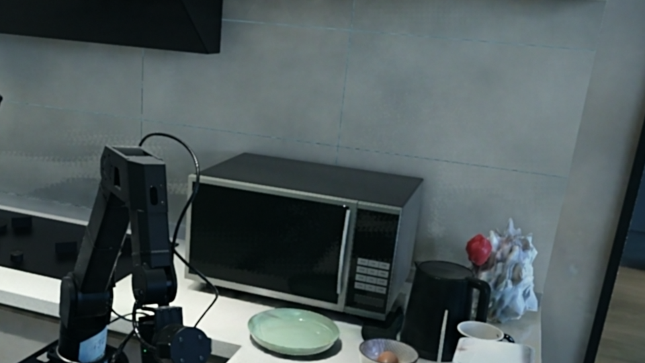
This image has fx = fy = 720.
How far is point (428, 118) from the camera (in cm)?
183.0
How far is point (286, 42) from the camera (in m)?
1.905
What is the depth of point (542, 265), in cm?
183.4
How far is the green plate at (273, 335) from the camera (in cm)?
156.8
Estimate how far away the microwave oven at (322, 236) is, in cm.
175.9
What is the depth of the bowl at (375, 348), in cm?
135.2
